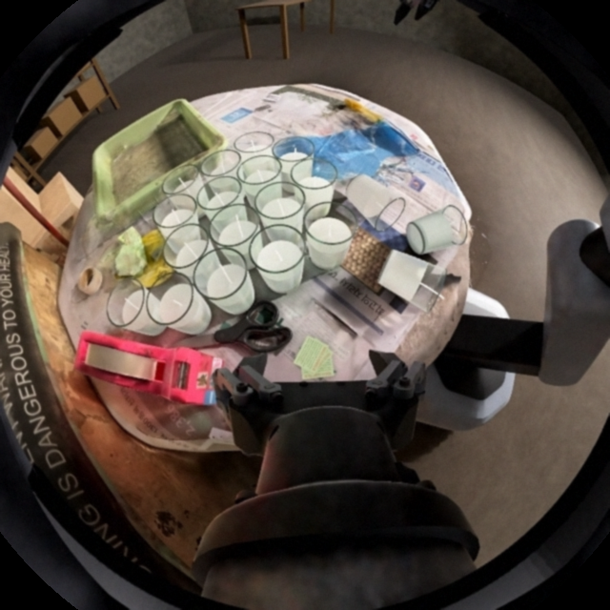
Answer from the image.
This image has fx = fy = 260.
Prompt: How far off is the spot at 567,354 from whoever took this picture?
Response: Depth: 33.5 centimetres.

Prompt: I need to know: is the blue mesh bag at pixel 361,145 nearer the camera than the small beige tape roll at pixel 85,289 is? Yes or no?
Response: no

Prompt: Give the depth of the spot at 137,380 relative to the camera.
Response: 27.3 centimetres.

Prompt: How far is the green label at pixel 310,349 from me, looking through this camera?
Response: 34.4 centimetres or so.

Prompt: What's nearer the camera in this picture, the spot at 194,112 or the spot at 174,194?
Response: The spot at 174,194 is nearer.

